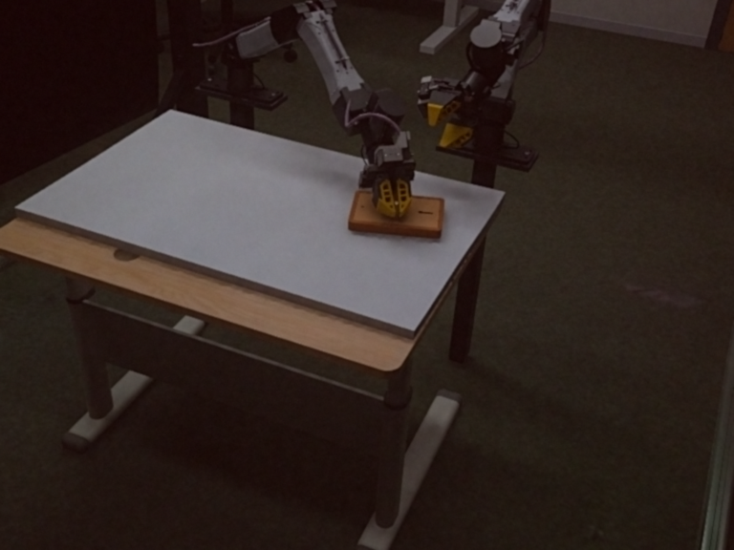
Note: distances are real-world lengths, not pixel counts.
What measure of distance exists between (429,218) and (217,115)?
6.384ft

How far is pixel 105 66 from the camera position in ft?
9.250

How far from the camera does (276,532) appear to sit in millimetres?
1748

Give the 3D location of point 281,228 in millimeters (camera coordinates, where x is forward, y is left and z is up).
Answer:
(1587, 158, 86)

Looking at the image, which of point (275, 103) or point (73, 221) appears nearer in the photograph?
point (73, 221)

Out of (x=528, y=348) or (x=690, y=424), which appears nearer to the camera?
(x=690, y=424)

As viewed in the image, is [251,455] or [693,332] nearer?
[251,455]

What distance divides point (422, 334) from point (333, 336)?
0.148 metres

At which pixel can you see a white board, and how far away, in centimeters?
(187,187), 169.5 centimeters

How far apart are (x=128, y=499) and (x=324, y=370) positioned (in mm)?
578

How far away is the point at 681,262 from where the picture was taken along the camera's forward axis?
2619 millimetres

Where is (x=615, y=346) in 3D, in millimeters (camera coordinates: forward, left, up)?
(2277, -656, -188)

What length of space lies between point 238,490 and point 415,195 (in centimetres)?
73.0

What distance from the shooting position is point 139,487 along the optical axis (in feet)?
6.000

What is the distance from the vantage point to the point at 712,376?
2.192 m

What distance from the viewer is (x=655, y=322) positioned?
2368 mm

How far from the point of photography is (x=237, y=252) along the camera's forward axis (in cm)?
151.4

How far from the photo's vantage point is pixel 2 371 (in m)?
2.105
